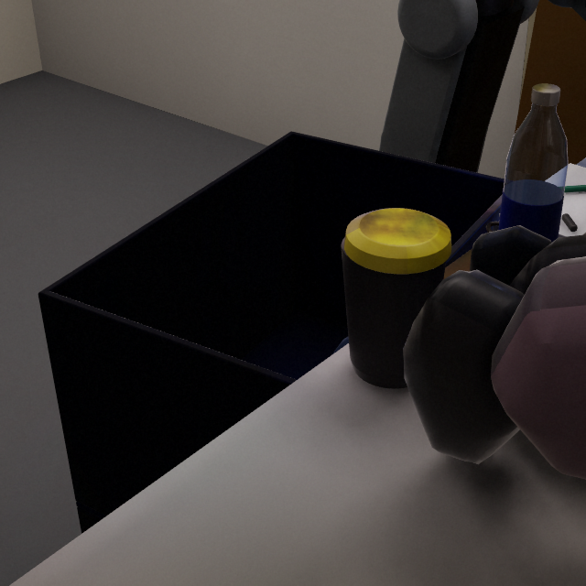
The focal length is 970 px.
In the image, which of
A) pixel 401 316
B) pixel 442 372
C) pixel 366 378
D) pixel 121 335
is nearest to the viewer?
pixel 442 372

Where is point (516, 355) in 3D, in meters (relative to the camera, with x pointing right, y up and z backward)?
(0.153, -0.043, -0.662)

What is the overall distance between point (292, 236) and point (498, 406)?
103.0 cm

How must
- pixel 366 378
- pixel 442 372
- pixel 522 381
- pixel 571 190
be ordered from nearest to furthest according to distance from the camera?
pixel 522 381 → pixel 442 372 → pixel 366 378 → pixel 571 190

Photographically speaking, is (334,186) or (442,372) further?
(334,186)

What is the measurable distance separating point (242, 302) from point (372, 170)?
31.2 centimetres

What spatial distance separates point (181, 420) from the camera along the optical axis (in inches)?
46.80

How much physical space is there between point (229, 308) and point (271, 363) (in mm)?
142

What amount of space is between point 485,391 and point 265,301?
1010 millimetres

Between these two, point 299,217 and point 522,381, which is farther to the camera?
point 299,217

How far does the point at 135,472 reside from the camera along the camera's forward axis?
1.29 meters

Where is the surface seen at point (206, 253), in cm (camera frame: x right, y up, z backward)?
(-13.5, 6.2, -151.6)

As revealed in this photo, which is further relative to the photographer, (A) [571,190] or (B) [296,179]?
(B) [296,179]

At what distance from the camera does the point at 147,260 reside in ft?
4.56

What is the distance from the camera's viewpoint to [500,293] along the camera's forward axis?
0.73m

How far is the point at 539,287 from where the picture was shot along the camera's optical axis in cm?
65.3

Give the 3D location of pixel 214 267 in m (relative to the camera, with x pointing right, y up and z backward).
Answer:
(-0.125, 0.040, -1.549)

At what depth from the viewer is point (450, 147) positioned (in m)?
1.80

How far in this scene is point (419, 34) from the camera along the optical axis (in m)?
1.65

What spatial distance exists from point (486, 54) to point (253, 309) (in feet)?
2.00

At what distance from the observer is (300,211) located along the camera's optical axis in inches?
67.67

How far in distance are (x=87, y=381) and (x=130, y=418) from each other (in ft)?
0.25

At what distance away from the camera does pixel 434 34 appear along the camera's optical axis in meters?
1.63
